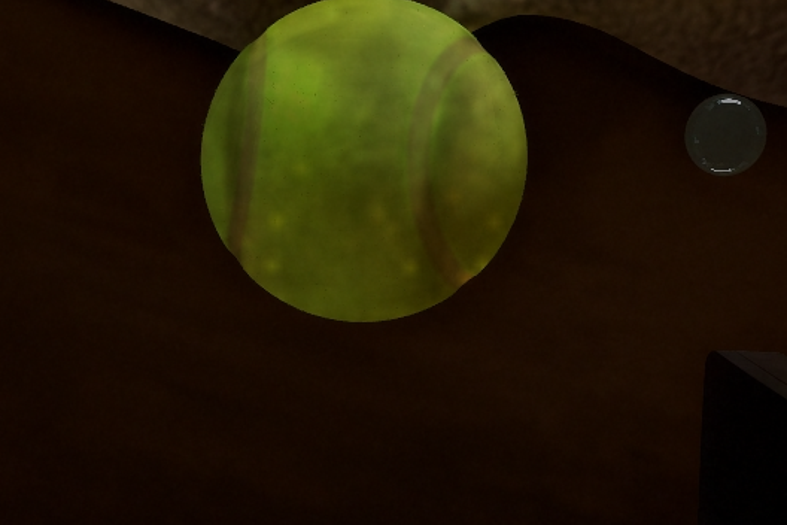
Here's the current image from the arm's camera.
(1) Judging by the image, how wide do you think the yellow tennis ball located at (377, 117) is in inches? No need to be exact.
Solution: It measures about 2 inches.
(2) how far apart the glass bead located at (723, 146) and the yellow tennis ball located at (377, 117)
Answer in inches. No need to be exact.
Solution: Close to 4 inches.
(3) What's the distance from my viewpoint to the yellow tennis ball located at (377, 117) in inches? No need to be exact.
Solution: Roughly 7 inches.
